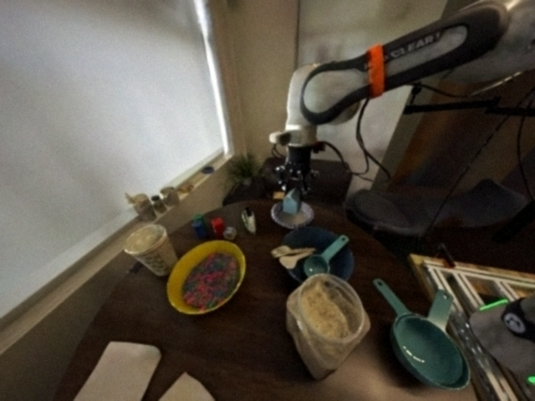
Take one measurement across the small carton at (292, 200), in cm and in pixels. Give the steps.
Physical span ≈ 8.2 cm
Endpoints: (292, 189), (292, 213)
Span in the image = 213 - 189 = 24 px
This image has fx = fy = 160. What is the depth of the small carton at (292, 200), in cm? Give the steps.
Distance from the camera = focal length × physical span / span in the image = 160 × 8.2 / 24 = 54.7 cm
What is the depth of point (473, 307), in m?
0.52
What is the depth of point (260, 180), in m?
1.79
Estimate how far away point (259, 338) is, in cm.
31.7
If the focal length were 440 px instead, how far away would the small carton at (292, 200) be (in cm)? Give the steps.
Distance from the camera = focal length × physical span / span in the image = 440 × 8.2 / 24 = 150.3 cm
